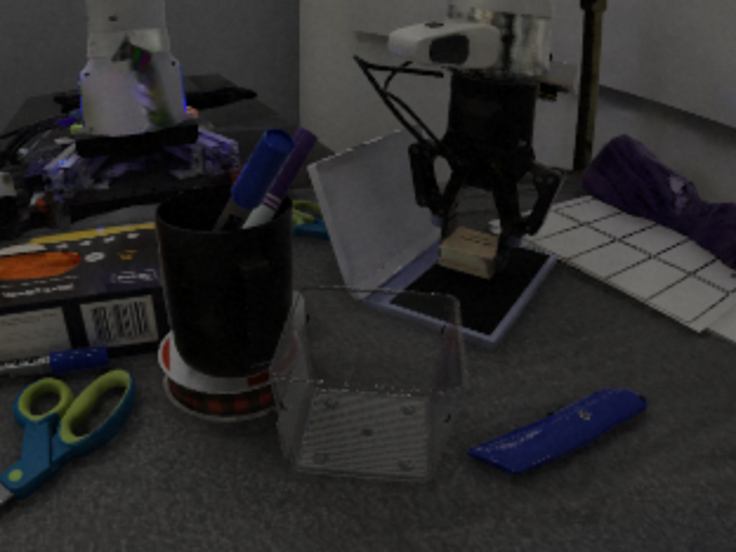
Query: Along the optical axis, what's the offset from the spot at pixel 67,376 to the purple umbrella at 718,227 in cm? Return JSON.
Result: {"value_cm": 21.1}
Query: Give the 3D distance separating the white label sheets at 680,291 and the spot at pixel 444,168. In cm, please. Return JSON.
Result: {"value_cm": 95.1}
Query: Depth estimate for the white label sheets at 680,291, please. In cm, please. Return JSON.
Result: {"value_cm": 54.1}
